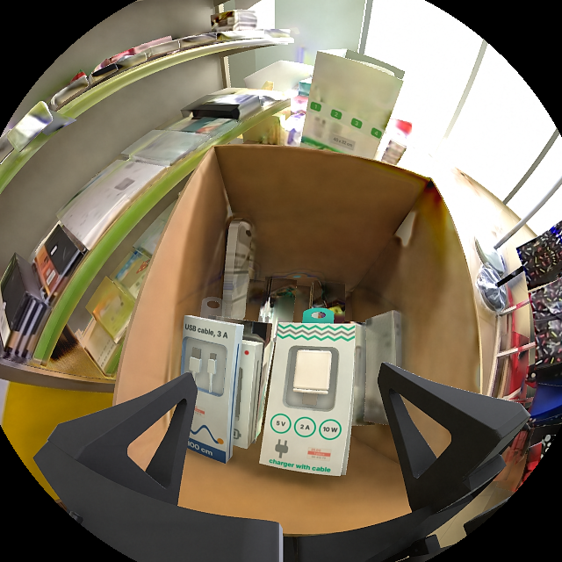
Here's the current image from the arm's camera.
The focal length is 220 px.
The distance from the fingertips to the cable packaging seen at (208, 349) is 160mm.
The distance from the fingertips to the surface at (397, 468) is 267mm.
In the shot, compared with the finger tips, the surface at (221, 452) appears lower.
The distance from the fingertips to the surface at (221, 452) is 209mm.
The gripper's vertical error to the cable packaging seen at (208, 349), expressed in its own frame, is 67mm down.
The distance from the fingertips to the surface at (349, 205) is 304mm.
